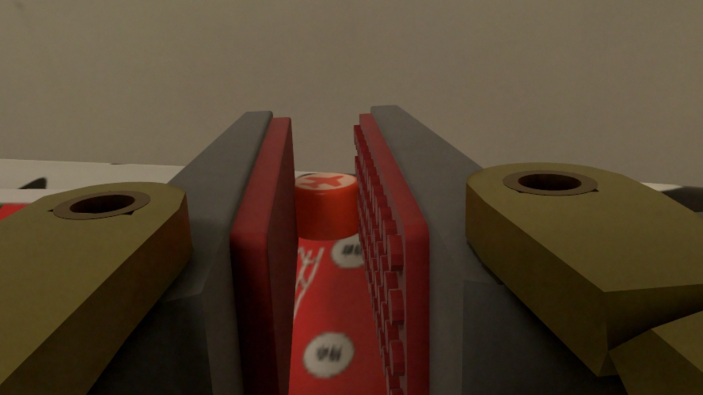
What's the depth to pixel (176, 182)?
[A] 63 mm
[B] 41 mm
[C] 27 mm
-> A
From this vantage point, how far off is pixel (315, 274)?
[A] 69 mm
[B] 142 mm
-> B
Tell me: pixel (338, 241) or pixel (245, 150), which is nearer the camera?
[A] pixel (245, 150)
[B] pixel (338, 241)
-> A
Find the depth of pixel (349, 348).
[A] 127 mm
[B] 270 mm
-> A
